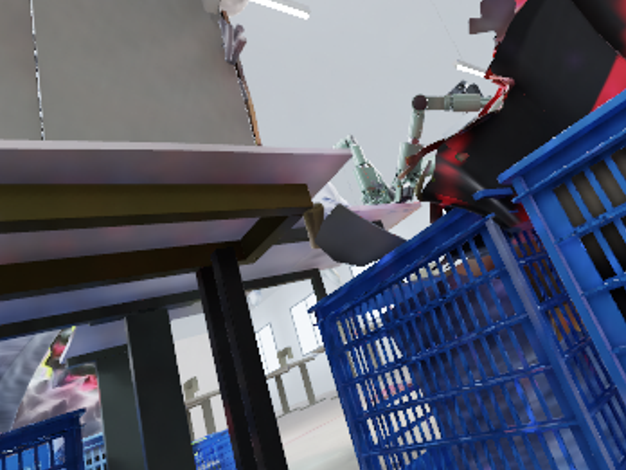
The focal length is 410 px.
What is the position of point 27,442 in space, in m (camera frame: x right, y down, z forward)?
(-0.684, 0.513, 1.337)

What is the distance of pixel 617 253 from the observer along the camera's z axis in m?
0.449

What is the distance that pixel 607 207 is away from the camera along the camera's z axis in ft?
1.459

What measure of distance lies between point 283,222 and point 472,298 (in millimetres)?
385

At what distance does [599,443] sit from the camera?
49.4cm

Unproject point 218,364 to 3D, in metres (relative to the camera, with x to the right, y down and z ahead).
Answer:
(-0.156, 0.238, 0.885)

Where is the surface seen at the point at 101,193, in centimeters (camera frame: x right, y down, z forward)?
(-26.6, -6.4, 63.8)

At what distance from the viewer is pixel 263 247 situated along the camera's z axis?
93.8 centimetres

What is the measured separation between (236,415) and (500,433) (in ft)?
1.562

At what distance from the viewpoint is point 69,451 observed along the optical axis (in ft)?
4.466

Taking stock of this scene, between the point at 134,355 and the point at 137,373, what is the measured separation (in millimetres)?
56

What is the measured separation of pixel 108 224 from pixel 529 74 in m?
0.632

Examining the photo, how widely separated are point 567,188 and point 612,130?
9.7 cm

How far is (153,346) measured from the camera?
153.1 centimetres

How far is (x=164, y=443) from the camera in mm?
1437

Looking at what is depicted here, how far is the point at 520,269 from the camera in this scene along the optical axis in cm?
59.4

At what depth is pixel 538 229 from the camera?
1.699ft
